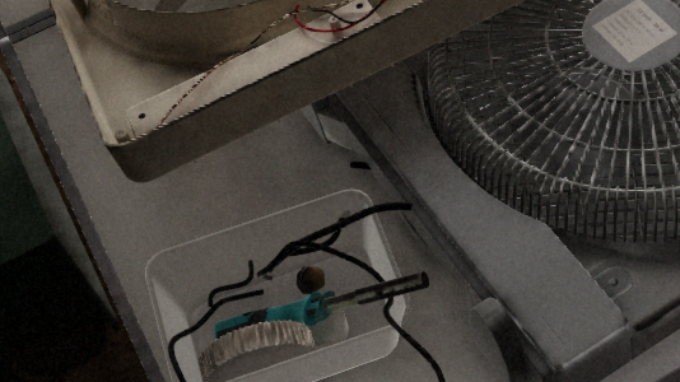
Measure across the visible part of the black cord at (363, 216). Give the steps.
True size: about 8.1 cm
Opposite edges: (305, 235), (408, 202)
Apparent size = sqrt((408 - 305)^2 + (235 - 202)^2) = 108 px
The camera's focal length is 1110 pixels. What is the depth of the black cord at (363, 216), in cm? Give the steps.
Depth = focal length * true size / apparent size = 1110 * 8.1 / 108 = 83.2 cm
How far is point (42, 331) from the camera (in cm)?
149.7
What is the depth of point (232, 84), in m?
0.821
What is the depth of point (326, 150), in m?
0.938
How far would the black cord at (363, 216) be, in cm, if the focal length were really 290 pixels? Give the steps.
Depth = focal length * true size / apparent size = 290 * 8.1 / 108 = 21.8 cm
